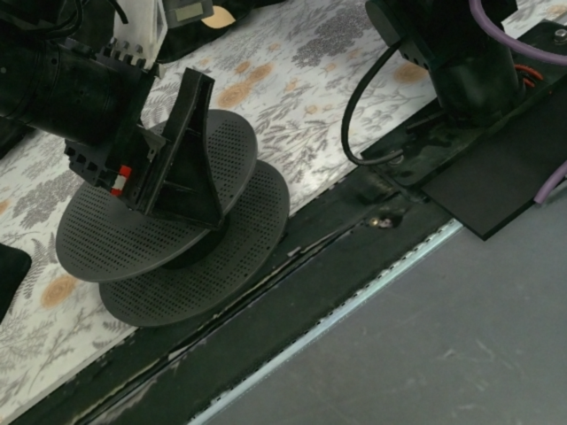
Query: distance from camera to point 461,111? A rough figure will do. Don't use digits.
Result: Fifty-two centimetres.
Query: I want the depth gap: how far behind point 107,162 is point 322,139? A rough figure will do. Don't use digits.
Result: Nineteen centimetres.
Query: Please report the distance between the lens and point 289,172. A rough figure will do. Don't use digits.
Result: Sixty-two centimetres.
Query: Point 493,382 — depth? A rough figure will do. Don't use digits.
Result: Thirty-nine centimetres.
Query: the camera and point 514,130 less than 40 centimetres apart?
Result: No.
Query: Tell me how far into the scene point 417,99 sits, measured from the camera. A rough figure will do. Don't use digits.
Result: Sixty-one centimetres.
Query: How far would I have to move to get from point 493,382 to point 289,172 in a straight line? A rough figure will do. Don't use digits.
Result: Twenty-nine centimetres.
